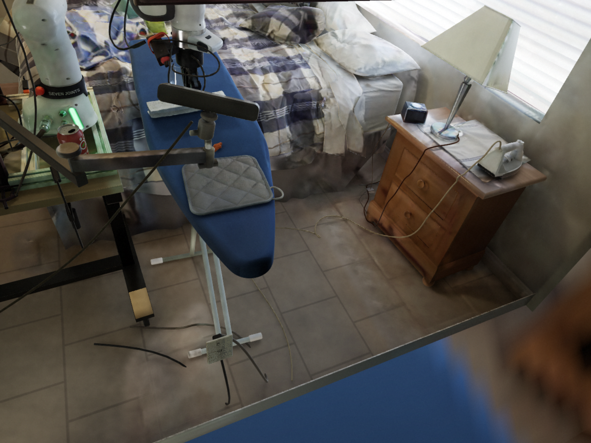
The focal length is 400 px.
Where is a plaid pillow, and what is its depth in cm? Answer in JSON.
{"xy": [276, 25], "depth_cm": 232.7}
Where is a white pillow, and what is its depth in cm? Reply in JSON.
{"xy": [355, 51], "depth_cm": 212.0}
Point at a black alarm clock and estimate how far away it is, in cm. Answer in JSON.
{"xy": [408, 110], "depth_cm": 189.5}
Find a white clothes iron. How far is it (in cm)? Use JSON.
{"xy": [508, 165], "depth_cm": 166.7}
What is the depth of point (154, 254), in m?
2.03
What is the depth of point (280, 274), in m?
2.03
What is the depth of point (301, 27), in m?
2.28
